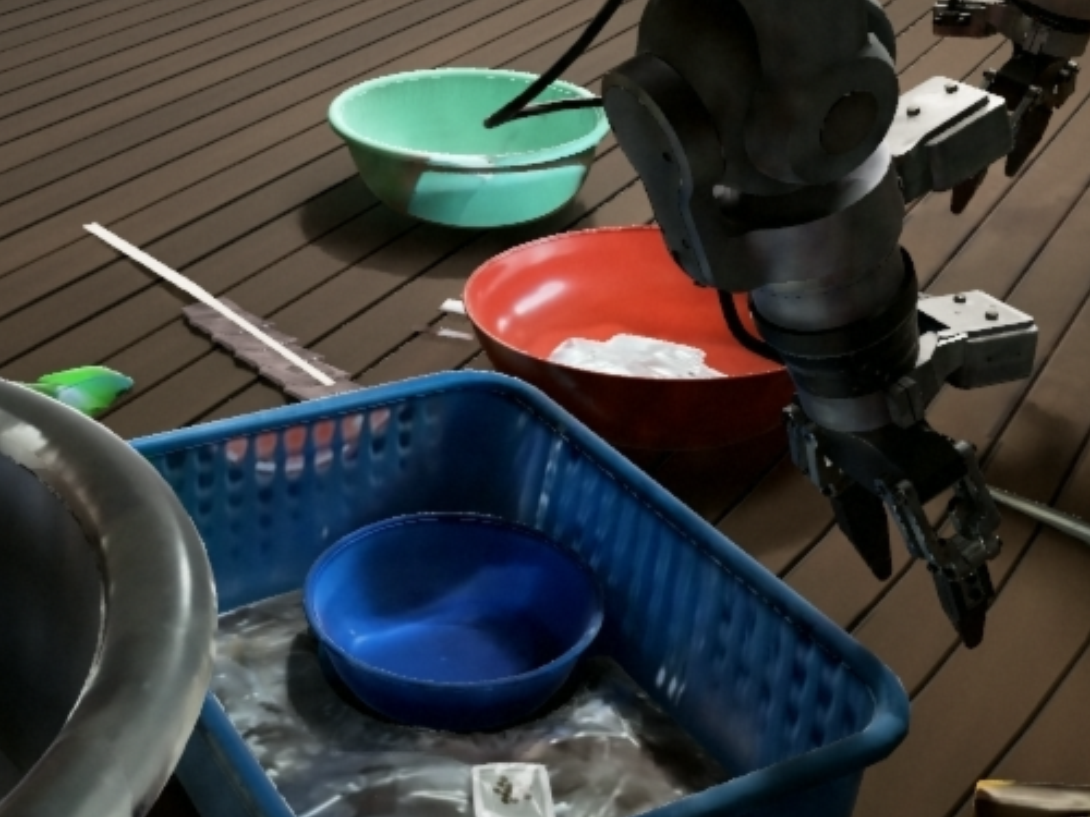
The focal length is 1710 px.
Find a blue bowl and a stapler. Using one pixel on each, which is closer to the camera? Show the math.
Blue bowl: pixel (410, 628), depth ≈ 102.3 cm
Stapler: pixel (1001, 811), depth ≈ 86.7 cm
Comparison: 86.7 < 102.3
Closer: stapler
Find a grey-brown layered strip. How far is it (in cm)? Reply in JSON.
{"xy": [253, 332], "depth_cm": 138.5}
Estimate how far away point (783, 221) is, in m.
0.66
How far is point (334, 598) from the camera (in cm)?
100.1
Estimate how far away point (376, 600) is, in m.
1.03
